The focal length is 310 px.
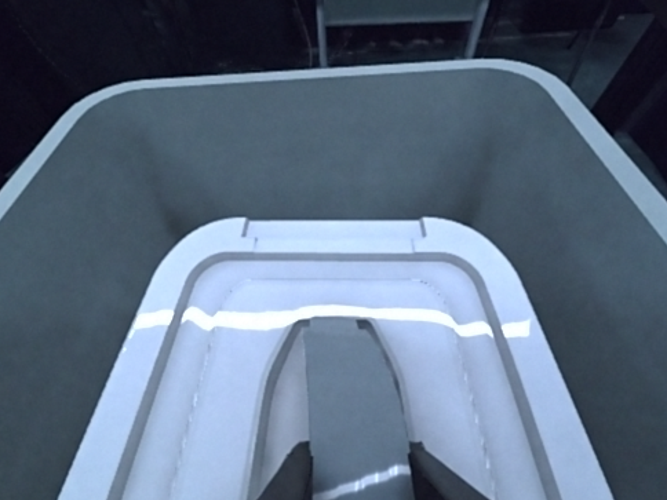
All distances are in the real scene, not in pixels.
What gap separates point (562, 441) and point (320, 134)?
7.57 inches

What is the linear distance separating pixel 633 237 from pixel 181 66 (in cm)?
179.8

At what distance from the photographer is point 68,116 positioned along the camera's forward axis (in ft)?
0.556

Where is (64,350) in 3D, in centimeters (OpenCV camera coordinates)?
(-13.1, 4.8, 14.9)

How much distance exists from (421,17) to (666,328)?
5.740 feet

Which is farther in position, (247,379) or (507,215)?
(507,215)

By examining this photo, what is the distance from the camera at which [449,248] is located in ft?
0.494

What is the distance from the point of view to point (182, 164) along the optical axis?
0.729 feet

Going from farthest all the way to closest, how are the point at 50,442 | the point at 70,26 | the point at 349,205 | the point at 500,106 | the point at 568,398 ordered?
the point at 70,26 → the point at 349,205 → the point at 500,106 → the point at 50,442 → the point at 568,398

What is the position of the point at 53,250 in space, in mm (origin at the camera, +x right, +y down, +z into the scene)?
(-136, 0, 147)

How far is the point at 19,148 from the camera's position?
136.0cm

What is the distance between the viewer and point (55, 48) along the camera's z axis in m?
1.137

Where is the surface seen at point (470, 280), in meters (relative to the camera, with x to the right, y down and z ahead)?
(0.064, 0.014, 0.147)

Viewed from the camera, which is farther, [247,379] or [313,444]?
[247,379]

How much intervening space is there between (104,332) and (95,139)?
0.111 m

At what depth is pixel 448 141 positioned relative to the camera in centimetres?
21.3

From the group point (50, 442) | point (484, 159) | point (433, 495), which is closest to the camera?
point (433, 495)

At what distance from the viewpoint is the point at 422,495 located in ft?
0.209

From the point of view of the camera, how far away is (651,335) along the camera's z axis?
0.113 metres

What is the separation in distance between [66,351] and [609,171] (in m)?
0.257

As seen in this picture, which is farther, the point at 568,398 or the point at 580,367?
the point at 580,367

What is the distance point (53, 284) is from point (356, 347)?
5.87 inches

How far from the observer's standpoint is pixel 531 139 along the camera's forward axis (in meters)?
0.173
